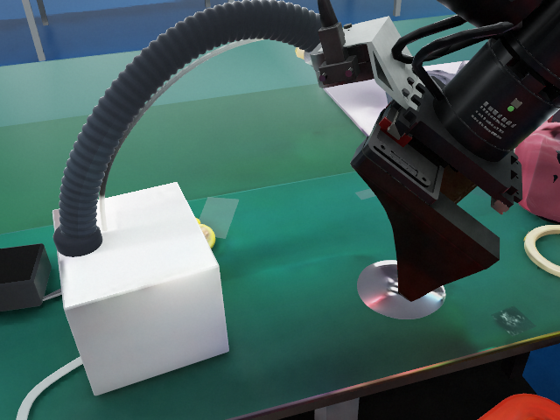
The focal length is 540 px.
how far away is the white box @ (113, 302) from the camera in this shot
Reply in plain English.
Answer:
The distance from the camera to the white box @ (113, 302) is 440 millimetres.
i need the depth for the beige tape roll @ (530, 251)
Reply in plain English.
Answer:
In camera coordinates, the beige tape roll @ (530, 251) has a depth of 627 millimetres.
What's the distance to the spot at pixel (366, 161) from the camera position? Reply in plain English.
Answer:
Measured from the camera, the spot at pixel (366, 161) is 301 millimetres away.
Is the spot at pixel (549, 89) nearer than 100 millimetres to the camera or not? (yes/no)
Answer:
no
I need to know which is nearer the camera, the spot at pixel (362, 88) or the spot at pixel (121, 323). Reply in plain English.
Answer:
Looking at the spot at pixel (362, 88) and the spot at pixel (121, 323), what sits nearer the lens is the spot at pixel (121, 323).
